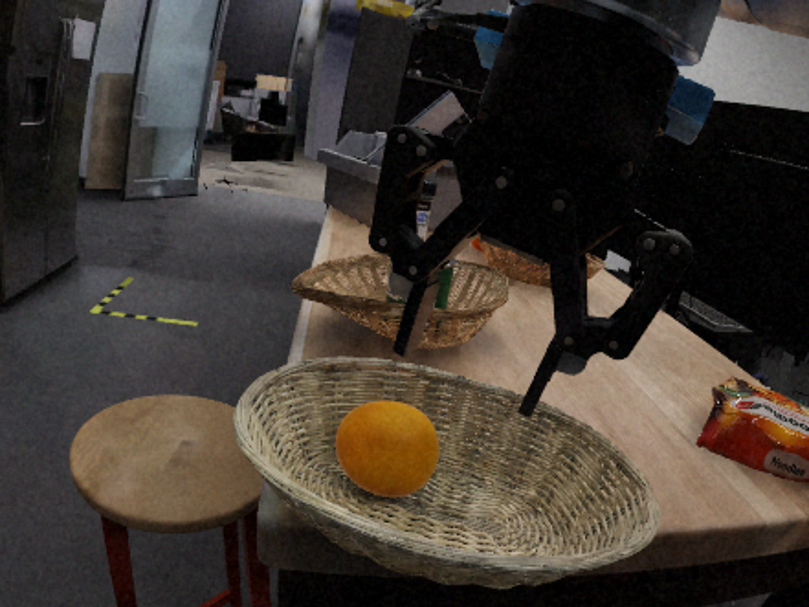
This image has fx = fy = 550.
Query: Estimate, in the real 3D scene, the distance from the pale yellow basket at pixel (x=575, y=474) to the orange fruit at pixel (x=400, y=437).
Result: 4.6in
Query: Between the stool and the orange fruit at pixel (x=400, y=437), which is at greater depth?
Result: The stool
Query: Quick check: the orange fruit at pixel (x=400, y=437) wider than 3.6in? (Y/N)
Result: N
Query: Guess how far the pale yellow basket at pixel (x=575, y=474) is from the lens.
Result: 13.0in
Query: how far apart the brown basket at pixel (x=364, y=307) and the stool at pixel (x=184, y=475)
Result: 18.0in
